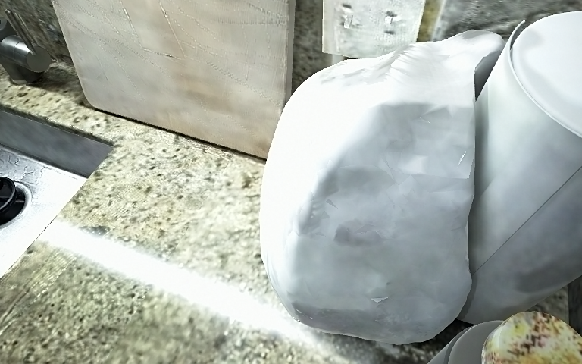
| farther from lens, the faucet @ x=18, y=63 or the white plastic bag @ x=354, y=230 | the faucet |
| the point at x=76, y=216 depth value | 0.535 m |
| the point at x=19, y=159 observed depth | 0.798 m |
| the point at x=280, y=196 depth from viewpoint | 0.360 m |
| the point at x=239, y=139 minus the point at x=380, y=130 depth | 0.289 m |
| the point at x=7, y=40 depth | 0.639 m |
| camera depth of the point at x=558, y=324 | 0.217 m |
